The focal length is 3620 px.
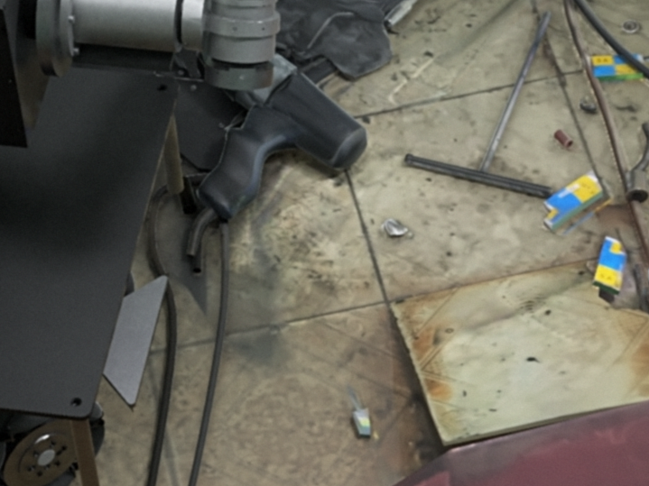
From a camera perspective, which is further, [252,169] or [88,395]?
[252,169]

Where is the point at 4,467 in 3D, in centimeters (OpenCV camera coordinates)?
(-36.9, 26.0, 417.8)

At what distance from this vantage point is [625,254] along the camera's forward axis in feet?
14.616

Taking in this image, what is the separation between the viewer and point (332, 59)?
15.338 ft

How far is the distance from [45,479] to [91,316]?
288 mm

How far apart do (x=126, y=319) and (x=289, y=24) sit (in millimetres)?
578

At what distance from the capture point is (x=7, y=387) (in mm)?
3986

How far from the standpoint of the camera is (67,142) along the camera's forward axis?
4.204m

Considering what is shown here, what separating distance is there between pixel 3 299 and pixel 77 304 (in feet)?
0.278

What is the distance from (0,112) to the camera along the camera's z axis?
3.955 metres

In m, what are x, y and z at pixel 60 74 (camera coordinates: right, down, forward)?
(-0.287, -0.184, 3.942)

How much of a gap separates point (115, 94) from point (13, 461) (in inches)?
17.61

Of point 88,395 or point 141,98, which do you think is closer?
point 88,395

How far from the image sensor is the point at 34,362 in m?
4.006

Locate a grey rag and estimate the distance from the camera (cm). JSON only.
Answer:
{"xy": [307, 26], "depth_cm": 467.1}

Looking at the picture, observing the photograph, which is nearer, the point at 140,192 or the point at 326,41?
the point at 140,192

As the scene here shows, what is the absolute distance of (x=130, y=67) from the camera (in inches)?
155.18

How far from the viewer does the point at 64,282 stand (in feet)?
13.366
